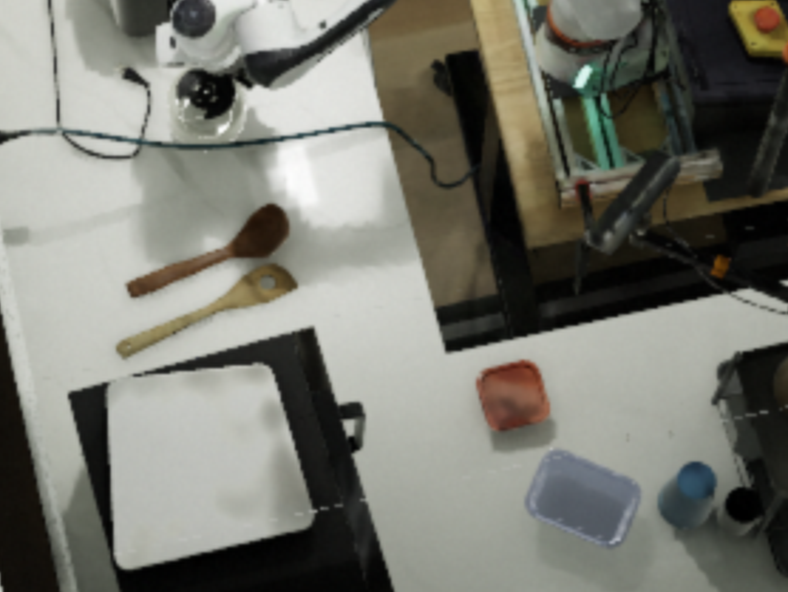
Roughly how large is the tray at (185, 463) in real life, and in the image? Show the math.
True size ≈ 26.0 cm
Edges: (110, 478), (291, 436)
Apparent size = √((291 - 110)² + (478 - 436)²) = 186 px
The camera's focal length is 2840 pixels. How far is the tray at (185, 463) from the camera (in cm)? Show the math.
Distance from the camera = focal length × true size / apparent size = 2840 × 26.0 / 186 = 397.0 cm
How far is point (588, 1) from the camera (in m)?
4.384
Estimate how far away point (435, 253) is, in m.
5.451
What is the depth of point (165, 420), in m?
4.001
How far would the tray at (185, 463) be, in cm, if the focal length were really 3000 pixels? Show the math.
Distance from the camera = focal length × true size / apparent size = 3000 × 26.0 / 186 = 419.4 cm
